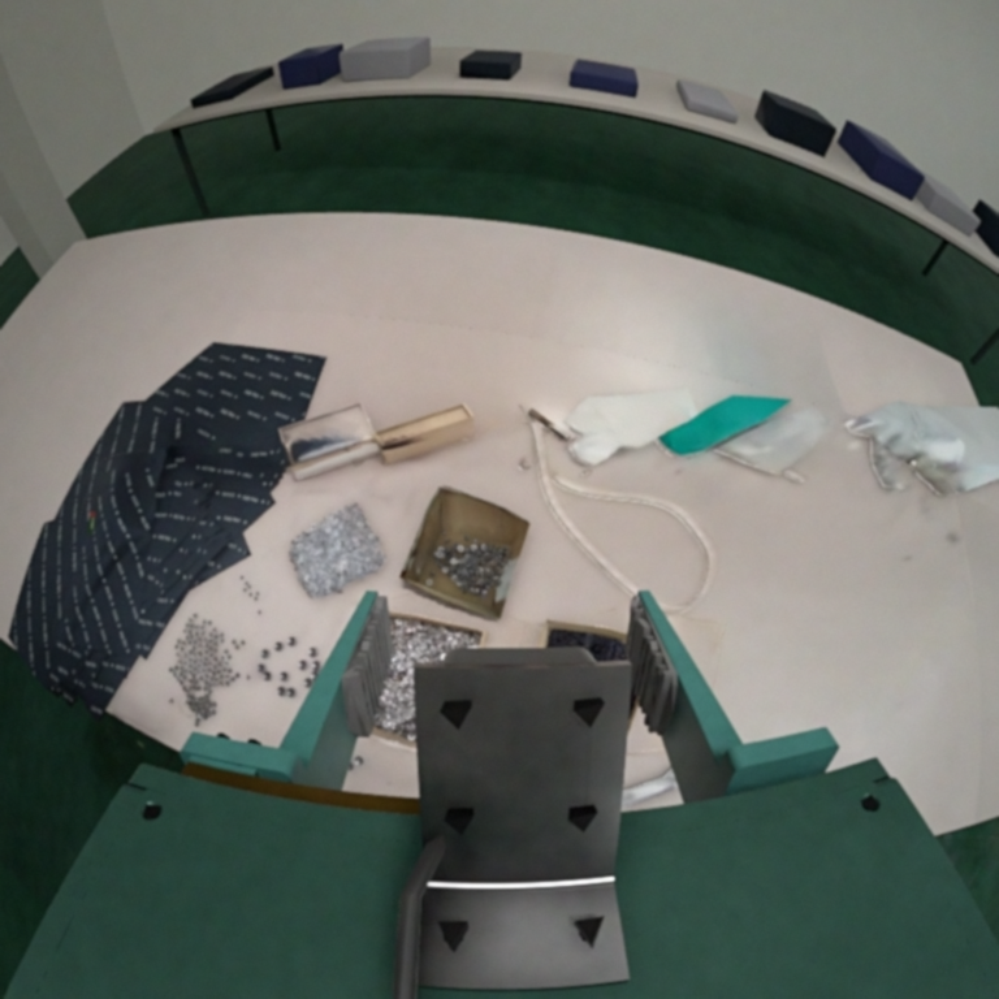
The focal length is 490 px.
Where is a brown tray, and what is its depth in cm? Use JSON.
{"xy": [448, 505], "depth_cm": 66.9}
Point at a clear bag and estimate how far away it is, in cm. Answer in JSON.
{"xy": [770, 450], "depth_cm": 75.3}
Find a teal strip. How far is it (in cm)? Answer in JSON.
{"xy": [731, 414], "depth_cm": 77.7}
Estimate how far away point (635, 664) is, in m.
0.141
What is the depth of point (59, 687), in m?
0.529
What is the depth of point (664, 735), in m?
0.120
